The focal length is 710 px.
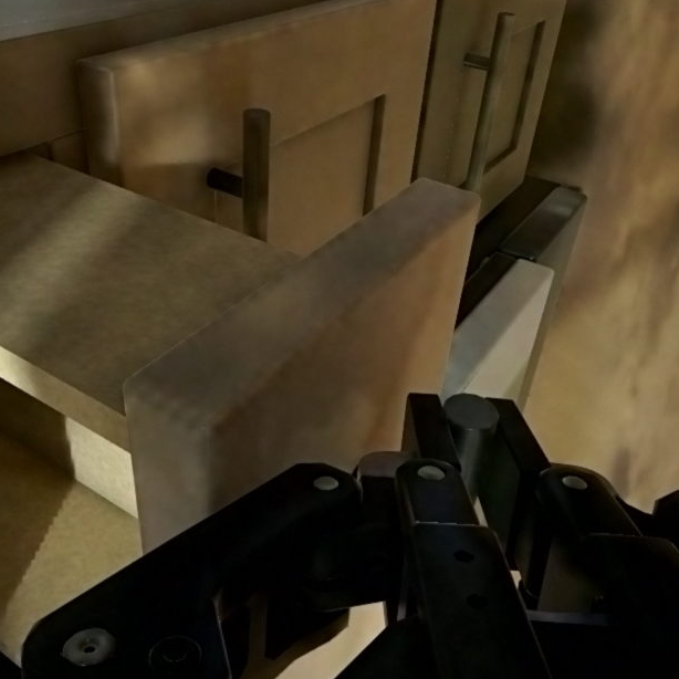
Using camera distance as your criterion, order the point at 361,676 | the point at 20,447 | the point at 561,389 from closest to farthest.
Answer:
the point at 361,676 < the point at 20,447 < the point at 561,389

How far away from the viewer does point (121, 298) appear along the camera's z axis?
0.19 m

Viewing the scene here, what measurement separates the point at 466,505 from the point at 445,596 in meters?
0.03

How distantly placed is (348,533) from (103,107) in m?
0.21

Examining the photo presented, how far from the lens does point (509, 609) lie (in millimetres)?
85

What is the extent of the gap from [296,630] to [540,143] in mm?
886

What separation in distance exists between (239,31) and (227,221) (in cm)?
9.2

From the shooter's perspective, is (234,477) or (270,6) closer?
(234,477)

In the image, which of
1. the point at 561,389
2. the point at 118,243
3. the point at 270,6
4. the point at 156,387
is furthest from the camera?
the point at 561,389

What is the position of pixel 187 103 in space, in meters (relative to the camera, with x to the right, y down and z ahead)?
(-0.063, -0.098, 0.293)

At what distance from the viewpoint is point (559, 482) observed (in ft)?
0.41

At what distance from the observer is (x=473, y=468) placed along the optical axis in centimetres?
15.5

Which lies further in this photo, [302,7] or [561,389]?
[561,389]

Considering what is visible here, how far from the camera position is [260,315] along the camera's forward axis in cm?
13.4

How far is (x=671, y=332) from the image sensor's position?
3.074 feet

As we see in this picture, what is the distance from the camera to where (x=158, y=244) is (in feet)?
0.70

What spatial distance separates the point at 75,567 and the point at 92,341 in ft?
0.60

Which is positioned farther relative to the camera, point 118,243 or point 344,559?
point 118,243

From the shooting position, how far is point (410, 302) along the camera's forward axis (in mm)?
169

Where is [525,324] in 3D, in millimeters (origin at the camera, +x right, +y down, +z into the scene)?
(170, -14, 655)

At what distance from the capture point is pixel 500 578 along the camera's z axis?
0.296 ft

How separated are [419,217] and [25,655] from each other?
0.13m

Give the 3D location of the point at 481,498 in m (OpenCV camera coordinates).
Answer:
(0.032, 0.035, 0.160)
